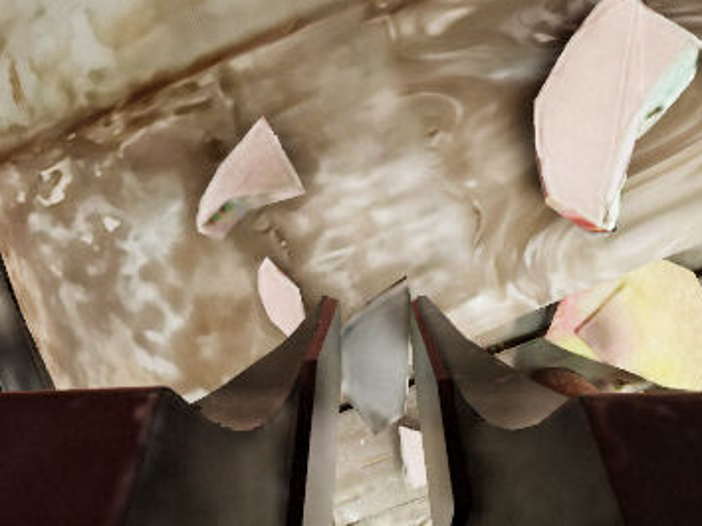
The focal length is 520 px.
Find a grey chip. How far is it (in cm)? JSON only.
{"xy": [383, 384], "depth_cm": 14.8}
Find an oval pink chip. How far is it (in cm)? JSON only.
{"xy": [290, 308], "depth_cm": 17.8}
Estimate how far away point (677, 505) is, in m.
0.029
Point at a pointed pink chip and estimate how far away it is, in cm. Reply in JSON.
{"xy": [252, 167], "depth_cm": 17.1}
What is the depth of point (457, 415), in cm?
8.4
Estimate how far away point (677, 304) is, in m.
0.387
